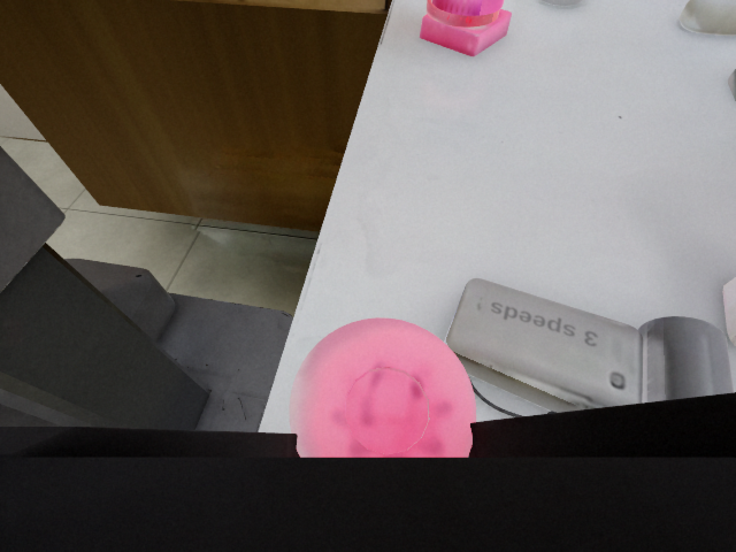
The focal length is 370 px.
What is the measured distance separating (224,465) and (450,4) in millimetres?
455

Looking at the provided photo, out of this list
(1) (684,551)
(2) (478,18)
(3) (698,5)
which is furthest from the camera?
(3) (698,5)

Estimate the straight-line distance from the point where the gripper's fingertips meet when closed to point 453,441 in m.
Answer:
0.02

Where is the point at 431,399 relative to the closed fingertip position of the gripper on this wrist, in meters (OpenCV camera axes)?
(0.013, -0.014, 0.001)

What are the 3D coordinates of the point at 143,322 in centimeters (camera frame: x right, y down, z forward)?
(-43.0, 8.9, 70.4)

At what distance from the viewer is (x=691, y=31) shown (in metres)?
0.42

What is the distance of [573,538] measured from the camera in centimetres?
1.7

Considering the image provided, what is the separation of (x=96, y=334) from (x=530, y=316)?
1.475 feet

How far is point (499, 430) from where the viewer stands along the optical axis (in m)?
0.07

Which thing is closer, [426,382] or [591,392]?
[426,382]

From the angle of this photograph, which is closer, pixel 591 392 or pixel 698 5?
pixel 591 392

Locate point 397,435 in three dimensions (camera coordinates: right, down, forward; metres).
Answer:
(0.007, 0.040, 0.093)

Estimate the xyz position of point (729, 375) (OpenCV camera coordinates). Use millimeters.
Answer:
(155, 43, 158)

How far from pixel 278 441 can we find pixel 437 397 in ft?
0.14

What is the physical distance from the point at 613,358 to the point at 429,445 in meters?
0.13

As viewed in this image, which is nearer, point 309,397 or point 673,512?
point 673,512

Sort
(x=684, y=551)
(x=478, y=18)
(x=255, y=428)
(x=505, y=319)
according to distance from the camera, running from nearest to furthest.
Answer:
(x=684, y=551), (x=505, y=319), (x=478, y=18), (x=255, y=428)

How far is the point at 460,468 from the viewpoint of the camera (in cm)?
2.1

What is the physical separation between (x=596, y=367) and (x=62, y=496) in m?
0.20

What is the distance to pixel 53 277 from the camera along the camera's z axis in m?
0.35

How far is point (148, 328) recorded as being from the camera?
0.72 metres

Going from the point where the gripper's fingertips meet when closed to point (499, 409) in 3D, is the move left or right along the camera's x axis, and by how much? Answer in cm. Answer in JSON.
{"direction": "right", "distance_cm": 5.9}

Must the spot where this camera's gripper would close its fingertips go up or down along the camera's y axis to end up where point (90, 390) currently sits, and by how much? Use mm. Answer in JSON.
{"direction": "down", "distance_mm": 83}

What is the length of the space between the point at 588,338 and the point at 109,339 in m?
0.48

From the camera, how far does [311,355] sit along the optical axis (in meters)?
0.10

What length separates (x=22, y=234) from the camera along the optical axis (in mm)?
302

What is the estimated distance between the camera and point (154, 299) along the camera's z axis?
2.386 ft
